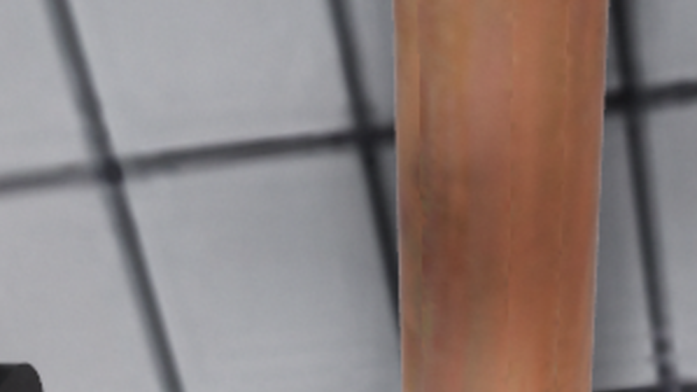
### Okay, the spot at (206, 344) versus the spot at (409, 341): which one's closer to the camera? Tell me briefly.
Going with the spot at (409, 341).

### Looking at this photo, what's the depth of the wooden stick at (481, 339)? Tell me briefly.
15.5 cm from the camera.

### What's the z-distance of the spot at (462, 290) from the camera? Tell me briefly.
Depth: 15.3 cm.

